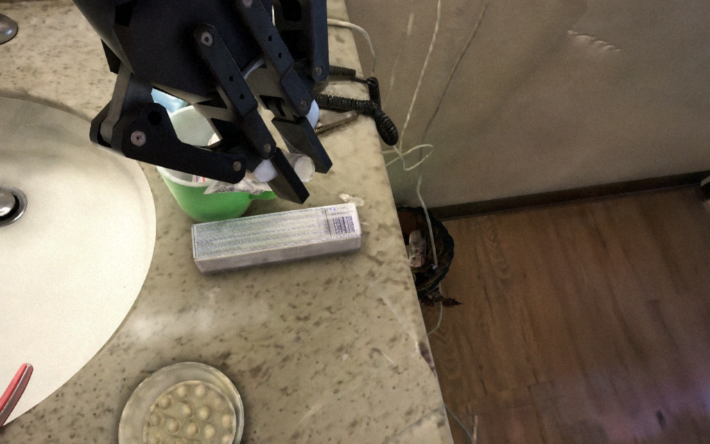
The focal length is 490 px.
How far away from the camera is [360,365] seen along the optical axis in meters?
0.418

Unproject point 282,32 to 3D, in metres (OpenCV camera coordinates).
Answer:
(-0.037, -0.096, 0.250)

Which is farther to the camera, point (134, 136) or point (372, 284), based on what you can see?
point (372, 284)

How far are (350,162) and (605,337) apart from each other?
1160mm

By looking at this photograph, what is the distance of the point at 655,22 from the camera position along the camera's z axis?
0.808 m

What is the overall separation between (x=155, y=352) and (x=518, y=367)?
1.100 meters

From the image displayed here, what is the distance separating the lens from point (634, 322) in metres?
1.377

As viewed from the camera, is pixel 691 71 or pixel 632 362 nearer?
pixel 691 71

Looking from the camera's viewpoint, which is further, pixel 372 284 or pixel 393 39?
pixel 393 39

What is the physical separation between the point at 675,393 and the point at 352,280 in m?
1.277

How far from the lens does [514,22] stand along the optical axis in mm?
743

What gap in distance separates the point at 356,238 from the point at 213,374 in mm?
162

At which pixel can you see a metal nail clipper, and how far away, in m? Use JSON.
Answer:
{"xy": [339, 119], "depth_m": 0.505}

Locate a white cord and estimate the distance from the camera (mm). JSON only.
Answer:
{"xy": [437, 22], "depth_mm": 616}

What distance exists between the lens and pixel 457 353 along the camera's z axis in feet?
4.230

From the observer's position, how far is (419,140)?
1008 mm

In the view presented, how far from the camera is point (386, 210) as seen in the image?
0.480 metres

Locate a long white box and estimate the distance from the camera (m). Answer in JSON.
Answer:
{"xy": [211, 237], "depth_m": 0.418}

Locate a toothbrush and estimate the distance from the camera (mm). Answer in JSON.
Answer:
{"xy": [12, 400], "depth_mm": 371}

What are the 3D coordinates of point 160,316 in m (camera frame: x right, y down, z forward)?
(-0.164, 0.080, 0.417)

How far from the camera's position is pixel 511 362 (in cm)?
129.5
